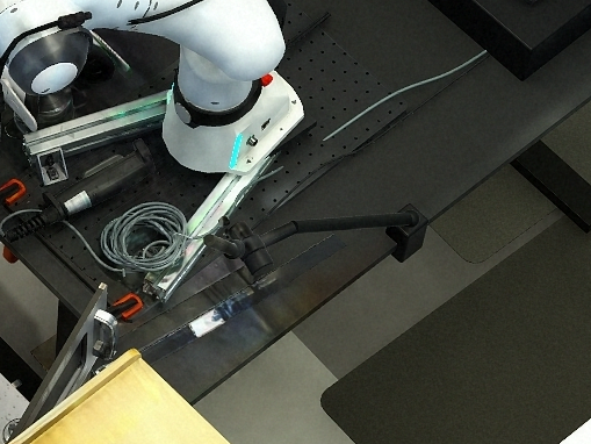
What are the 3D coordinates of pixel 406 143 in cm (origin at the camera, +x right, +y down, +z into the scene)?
(17.4, -12.2, 468.0)

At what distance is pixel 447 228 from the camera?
5.42 meters

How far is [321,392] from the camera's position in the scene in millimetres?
5223

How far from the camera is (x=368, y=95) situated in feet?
15.44

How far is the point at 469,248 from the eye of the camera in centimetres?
540.1

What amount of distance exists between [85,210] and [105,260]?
3.66 inches

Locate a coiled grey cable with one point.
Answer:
[139, 215]

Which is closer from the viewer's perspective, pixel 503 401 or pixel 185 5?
pixel 185 5

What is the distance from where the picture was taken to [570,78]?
4778mm

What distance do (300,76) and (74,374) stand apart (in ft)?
2.36

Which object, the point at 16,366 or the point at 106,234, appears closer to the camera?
the point at 106,234

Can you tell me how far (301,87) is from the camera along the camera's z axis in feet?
15.46

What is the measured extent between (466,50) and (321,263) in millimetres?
474

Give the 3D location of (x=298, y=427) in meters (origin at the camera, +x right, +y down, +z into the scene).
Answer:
(0.006, 0.353, 5.183)

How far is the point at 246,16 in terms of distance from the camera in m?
4.22

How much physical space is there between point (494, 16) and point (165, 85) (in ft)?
1.73

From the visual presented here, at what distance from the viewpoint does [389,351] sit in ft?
17.30

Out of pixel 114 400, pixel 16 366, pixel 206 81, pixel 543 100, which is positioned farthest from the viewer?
pixel 16 366
